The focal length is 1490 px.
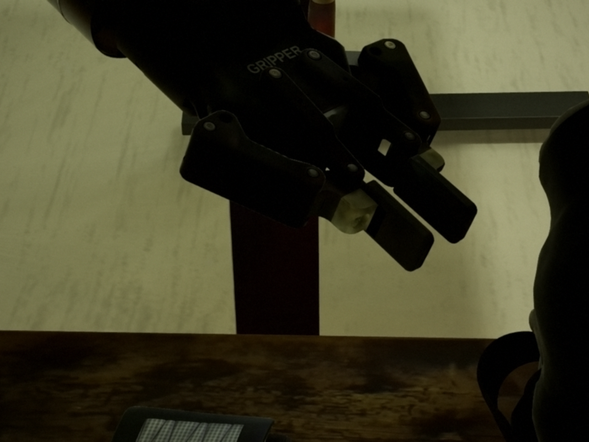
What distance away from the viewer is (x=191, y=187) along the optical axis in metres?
2.355

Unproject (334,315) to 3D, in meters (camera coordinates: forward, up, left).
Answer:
(2.098, -0.133, -0.056)

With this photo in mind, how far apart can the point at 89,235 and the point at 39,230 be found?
0.258 feet

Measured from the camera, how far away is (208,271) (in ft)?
7.162

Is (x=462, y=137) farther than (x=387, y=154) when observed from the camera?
Yes

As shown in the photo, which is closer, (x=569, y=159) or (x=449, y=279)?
(x=569, y=159)

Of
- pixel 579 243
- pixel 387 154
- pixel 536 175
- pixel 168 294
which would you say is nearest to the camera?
pixel 579 243

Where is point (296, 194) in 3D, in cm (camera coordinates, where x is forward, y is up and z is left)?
(61.5, 1.1, -0.1)

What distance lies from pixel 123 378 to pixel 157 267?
51.43 inches

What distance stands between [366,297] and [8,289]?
51.8 centimetres

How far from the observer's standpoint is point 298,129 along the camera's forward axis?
0.640m

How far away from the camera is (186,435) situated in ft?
2.681

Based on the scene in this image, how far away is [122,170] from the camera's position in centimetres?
239.4

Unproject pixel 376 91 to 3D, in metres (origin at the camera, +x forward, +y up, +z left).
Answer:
(0.694, 0.060, -0.038)

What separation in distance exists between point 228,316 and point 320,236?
22.7 cm

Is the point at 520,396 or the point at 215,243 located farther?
the point at 215,243

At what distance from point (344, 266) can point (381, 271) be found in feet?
0.183

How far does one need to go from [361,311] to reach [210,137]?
150.5 centimetres

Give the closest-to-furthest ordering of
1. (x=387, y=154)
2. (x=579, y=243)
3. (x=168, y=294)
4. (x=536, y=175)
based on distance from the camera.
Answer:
(x=579, y=243), (x=387, y=154), (x=168, y=294), (x=536, y=175)

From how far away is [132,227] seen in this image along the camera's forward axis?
2.271 m

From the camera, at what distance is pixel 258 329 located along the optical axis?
141.2cm

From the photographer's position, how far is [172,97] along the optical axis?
66.9cm

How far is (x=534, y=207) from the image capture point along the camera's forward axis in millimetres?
2297
